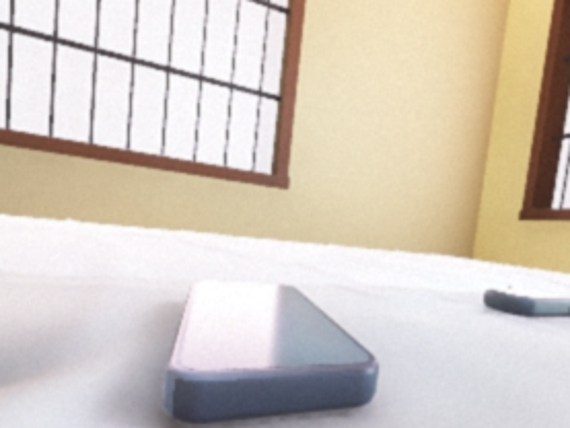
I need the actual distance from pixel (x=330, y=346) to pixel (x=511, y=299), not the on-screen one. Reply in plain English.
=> Just about 0.185 m.
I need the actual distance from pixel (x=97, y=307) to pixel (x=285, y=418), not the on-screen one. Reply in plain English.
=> Just about 0.112 m.
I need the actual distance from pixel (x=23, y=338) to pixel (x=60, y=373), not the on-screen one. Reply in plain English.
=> Just about 0.035 m.
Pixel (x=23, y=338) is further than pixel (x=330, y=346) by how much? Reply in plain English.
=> Approximately 0.031 m.
